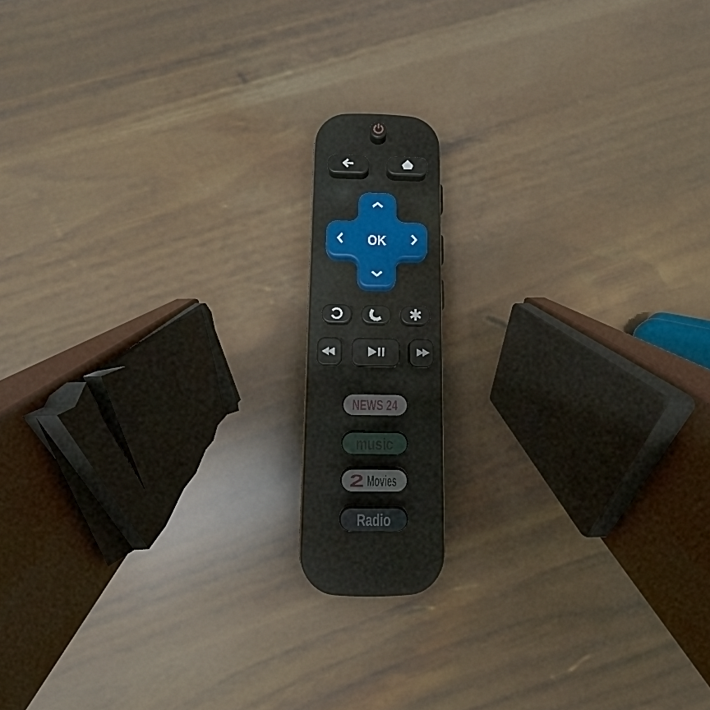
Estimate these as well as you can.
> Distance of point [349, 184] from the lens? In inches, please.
That's 3.5 inches.
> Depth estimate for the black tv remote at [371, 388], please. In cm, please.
8.1 centimetres, roughly.
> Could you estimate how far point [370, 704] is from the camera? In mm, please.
Approximately 86 millimetres.
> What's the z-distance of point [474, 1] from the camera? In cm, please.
Roughly 11.9 centimetres.
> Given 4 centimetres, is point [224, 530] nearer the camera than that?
no
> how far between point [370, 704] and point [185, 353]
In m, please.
Approximately 0.118 metres.
